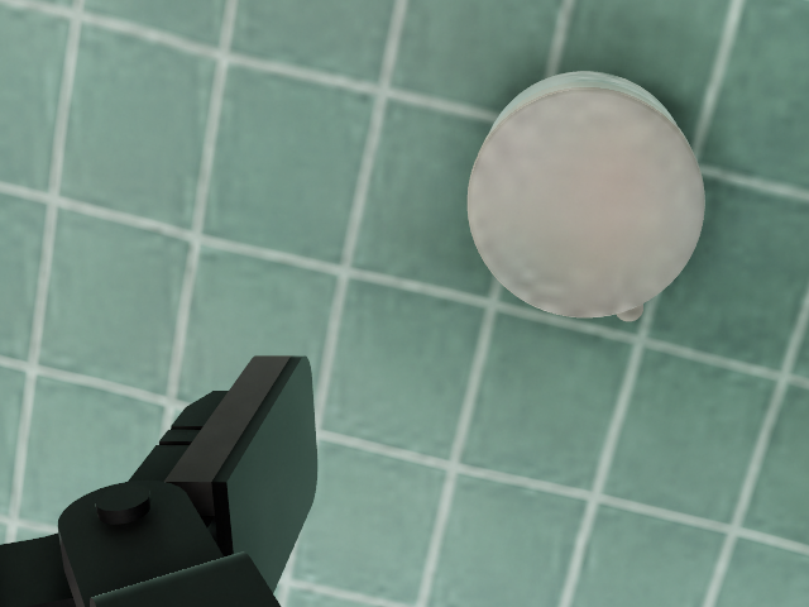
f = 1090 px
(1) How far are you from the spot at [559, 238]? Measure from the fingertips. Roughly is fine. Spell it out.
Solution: Four inches
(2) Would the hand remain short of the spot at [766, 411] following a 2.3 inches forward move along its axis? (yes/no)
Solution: Yes
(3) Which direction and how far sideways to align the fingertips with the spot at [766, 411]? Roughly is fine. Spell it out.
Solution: Two inches to the right
